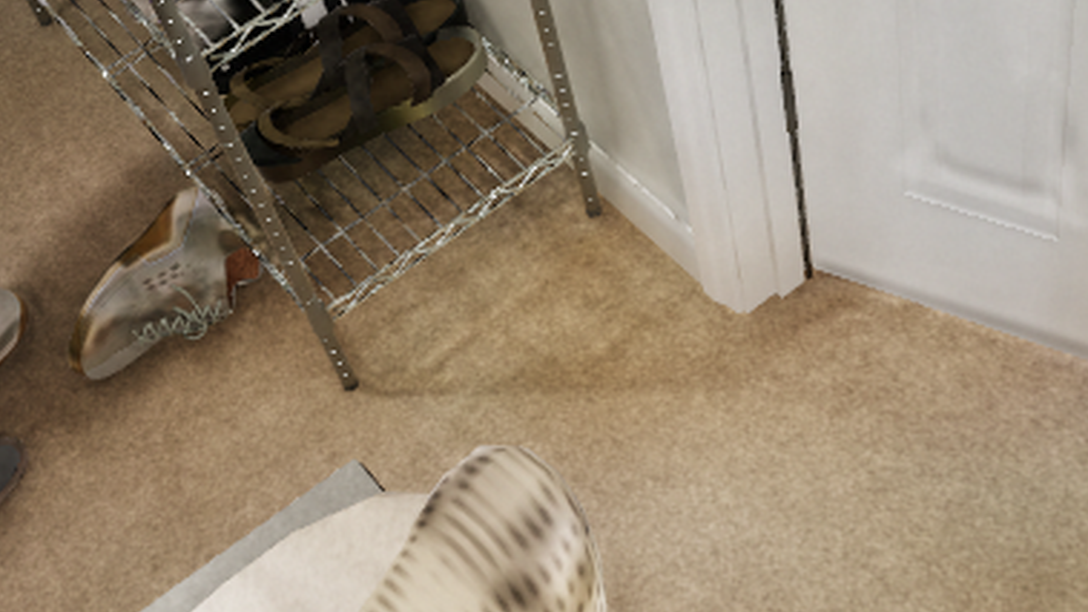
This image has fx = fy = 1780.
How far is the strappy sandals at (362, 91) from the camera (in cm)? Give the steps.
Real size ≈ 10.4 cm
Endpoints: (345, 57), (384, 134)
Apparent size = √((384 − 345)² + (134 − 57)²) = 86 px
Depth = focal length × real size ÷ apparent size = 1780 × 10.4 ÷ 86 = 215.3 cm
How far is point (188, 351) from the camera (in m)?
2.24
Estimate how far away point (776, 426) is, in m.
1.97
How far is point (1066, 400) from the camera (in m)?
1.91
